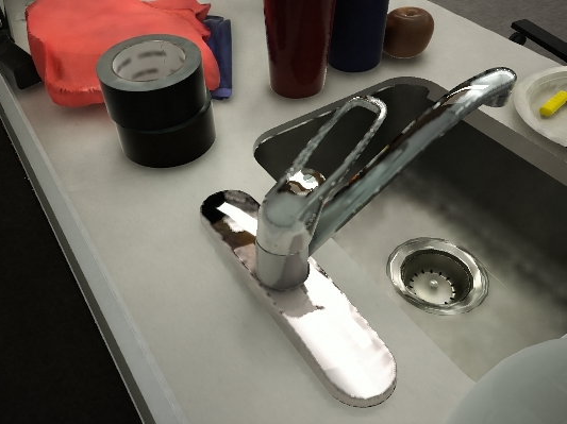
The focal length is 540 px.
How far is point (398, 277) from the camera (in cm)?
65.9
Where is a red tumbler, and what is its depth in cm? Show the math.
Location: (303, 67)
Opposite edges: (267, 49), (329, 49)
Span in the image = 329 - 267 = 62 px
Actual span ≈ 7.5 cm
Depth = focal length · actual span / span in the image = 540 · 7.5 / 62 = 65.3 cm
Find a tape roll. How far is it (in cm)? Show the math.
Location: (130, 72)
Opposite edges: (101, 90), (204, 73)
Span in the image = √((204 - 101)² + (90 - 73)²) = 104 px
Actual span ≈ 10.8 cm
Depth = focal length · actual span / span in the image = 540 · 10.8 / 104 = 56.1 cm
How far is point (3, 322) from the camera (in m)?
1.525
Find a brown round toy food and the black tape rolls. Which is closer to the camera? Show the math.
Brown round toy food: at (407, 29), depth ≈ 67.8 cm
Black tape rolls: at (199, 135), depth ≈ 58.9 cm
Depths: 58.9 < 67.8
Closer: black tape rolls
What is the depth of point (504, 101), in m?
0.429
